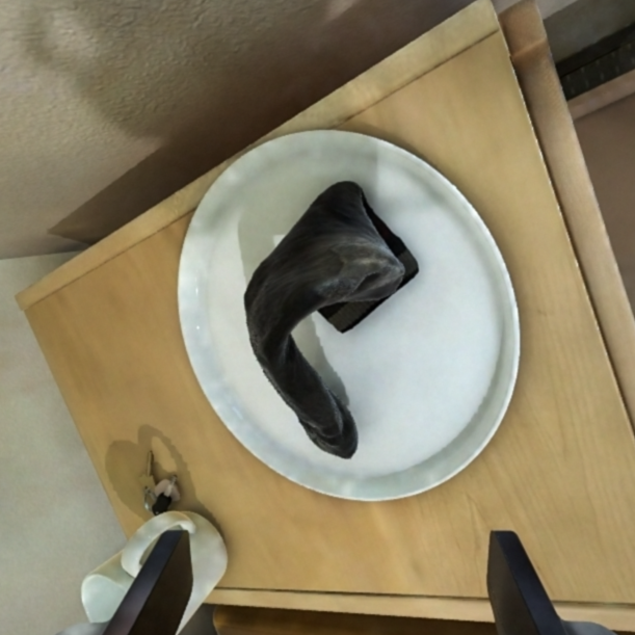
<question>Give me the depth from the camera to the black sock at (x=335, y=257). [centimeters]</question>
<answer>20 cm.</answer>
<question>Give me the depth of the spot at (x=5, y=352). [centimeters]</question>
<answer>67 cm.</answer>
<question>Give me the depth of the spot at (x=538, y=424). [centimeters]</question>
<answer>27 cm.</answer>
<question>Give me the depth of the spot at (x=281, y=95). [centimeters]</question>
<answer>48 cm.</answer>
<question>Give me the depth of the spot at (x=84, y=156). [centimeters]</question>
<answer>47 cm.</answer>
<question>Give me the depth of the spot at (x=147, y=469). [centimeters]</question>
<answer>48 cm.</answer>
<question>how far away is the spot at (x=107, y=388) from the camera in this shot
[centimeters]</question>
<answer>48 cm.</answer>
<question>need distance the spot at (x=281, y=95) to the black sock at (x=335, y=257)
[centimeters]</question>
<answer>36 cm.</answer>
